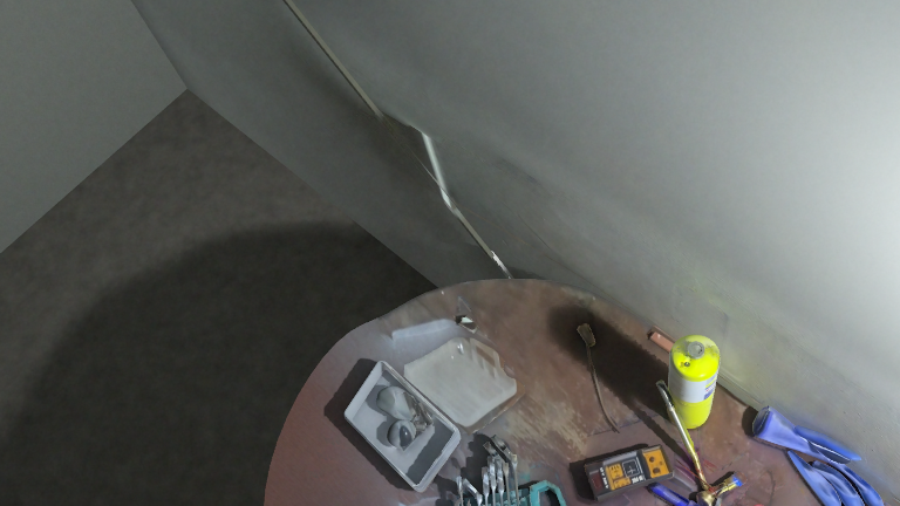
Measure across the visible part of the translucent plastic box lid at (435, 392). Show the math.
True span ~ 26.4 cm
Edge pixels: (376, 450), (485, 344)
Span in pixels = sqrt((485 - 376)**2 + (450 - 344)**2) = 152 px
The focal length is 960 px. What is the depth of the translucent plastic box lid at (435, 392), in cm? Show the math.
Depth = focal length * true span / span in pixels = 960 * 26.4 / 152 = 166.7 cm
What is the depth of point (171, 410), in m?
2.600
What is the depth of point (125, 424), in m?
2.606
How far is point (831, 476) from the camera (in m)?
1.474
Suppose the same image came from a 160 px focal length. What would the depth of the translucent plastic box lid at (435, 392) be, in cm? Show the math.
Depth = focal length * true span / span in pixels = 160 * 26.4 / 152 = 27.8 cm
